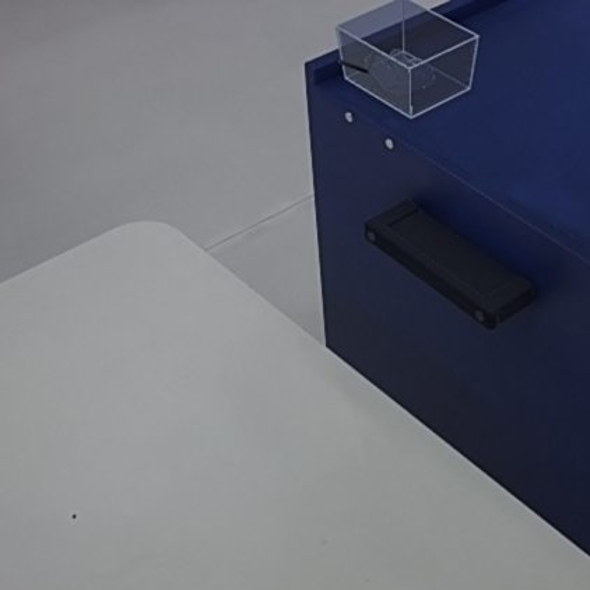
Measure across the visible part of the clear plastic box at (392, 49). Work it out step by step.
Actual span ~ 11.1 cm
Edges: (340, 22), (468, 89)
Span in the image = sqrt((468 - 340)**2 + (89 - 22)**2) = 144 px
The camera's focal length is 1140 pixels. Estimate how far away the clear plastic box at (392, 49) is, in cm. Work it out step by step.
Depth = focal length * actual span / span in the image = 1140 * 11.1 / 144 = 87.9 cm
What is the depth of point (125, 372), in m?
0.87
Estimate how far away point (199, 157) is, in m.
2.31
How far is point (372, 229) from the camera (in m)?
0.84
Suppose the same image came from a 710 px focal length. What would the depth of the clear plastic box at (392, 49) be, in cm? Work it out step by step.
Depth = focal length * actual span / span in the image = 710 * 11.1 / 144 = 54.7 cm
